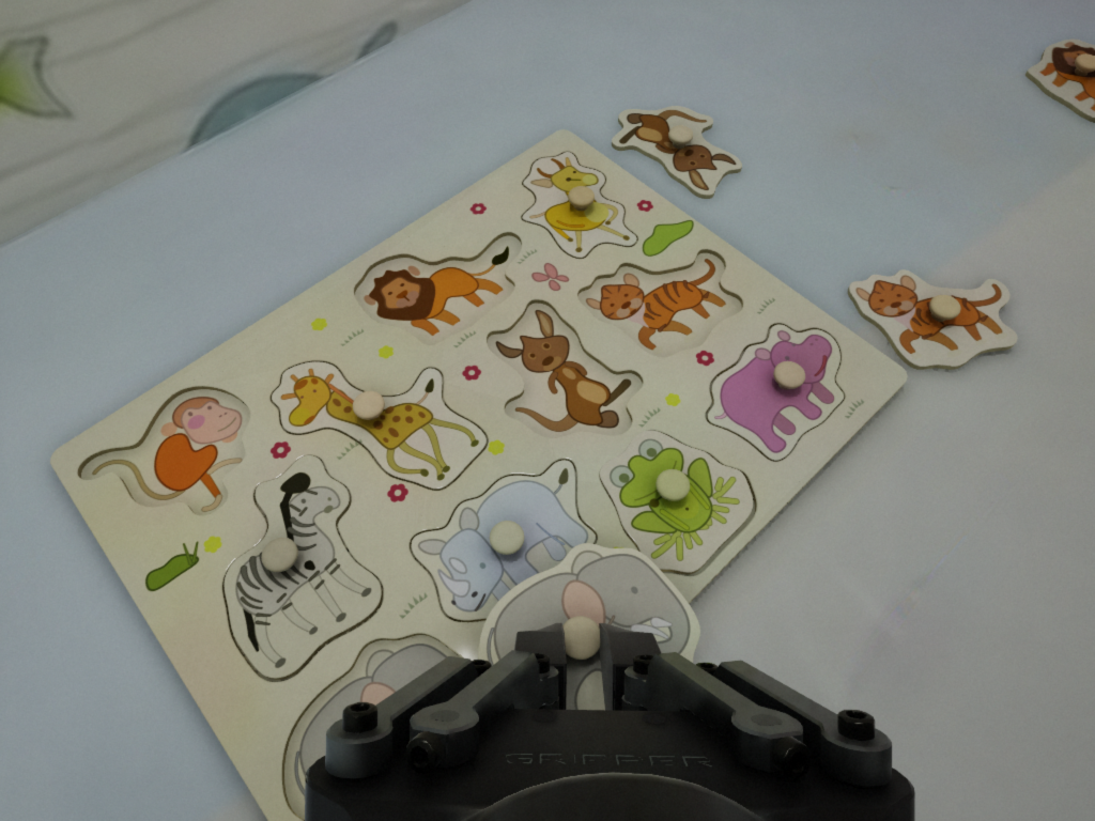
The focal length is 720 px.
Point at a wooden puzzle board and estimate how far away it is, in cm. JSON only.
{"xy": [620, 309], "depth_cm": 33.2}
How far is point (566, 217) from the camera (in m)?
0.357
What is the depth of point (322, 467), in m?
0.289
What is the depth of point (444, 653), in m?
0.255
